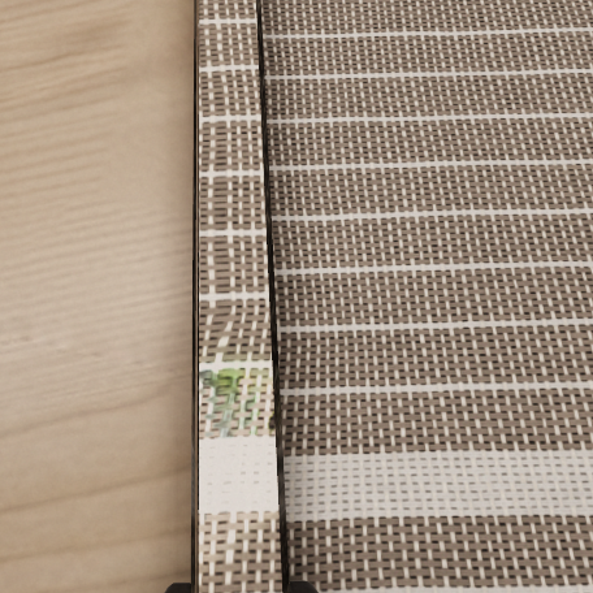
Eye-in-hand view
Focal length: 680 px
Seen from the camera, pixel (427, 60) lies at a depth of 166 millimeters.
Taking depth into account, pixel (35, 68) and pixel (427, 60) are 95 millimeters apart.
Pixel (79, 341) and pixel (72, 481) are 28 millimeters apart.
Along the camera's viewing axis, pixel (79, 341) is 134 millimeters out.
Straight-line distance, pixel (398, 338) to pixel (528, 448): 30 millimeters.
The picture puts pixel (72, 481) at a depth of 122 millimeters.
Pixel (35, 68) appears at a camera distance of 164 millimeters.
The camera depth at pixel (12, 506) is 119 millimeters.
